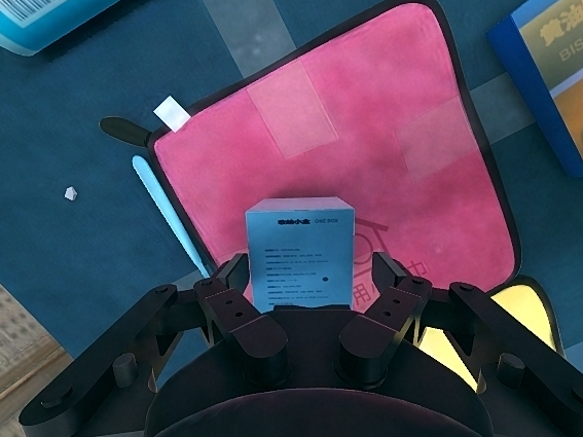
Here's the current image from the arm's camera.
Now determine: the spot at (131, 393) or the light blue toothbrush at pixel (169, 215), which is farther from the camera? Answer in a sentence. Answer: For the spot at (131, 393) versus the light blue toothbrush at pixel (169, 215), the deeper object is the light blue toothbrush at pixel (169, 215).
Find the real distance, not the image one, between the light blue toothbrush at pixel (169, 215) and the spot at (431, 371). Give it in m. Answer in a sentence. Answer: In the real scene, the light blue toothbrush at pixel (169, 215) and the spot at (431, 371) are separated by 0.226 m, point to point.
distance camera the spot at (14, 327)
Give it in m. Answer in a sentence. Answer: The spot at (14, 327) appears at a camera distance of 0.432 m.
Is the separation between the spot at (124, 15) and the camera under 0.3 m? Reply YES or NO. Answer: YES
